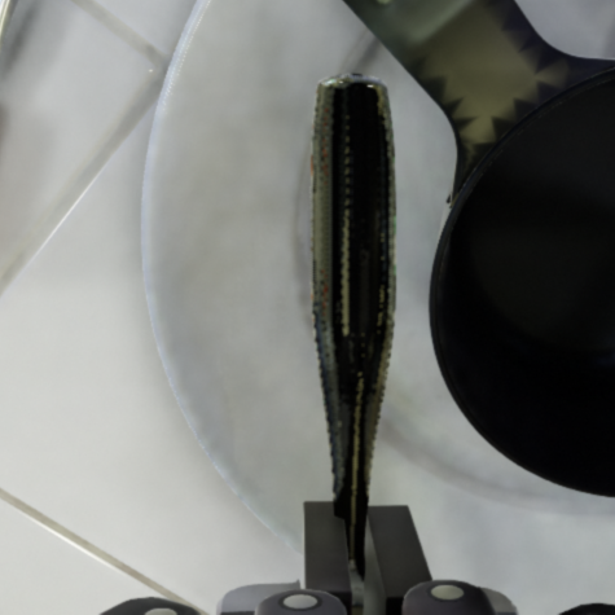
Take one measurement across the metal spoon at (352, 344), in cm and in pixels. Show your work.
Actual span ≈ 1.2 cm
Endpoints: (314, 344), (391, 344)
Apparent span = 391 - 314 = 77 px
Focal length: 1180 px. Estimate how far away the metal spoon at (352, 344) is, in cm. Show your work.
Distance = focal length * actual span / apparent span = 1180 * 1.2 / 77 = 18.4 cm
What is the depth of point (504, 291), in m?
0.262
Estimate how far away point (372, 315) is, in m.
0.178
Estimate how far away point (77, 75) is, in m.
0.247
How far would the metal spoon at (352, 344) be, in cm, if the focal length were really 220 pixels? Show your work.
Distance = focal length * actual span / apparent span = 220 * 1.2 / 77 = 3.4 cm
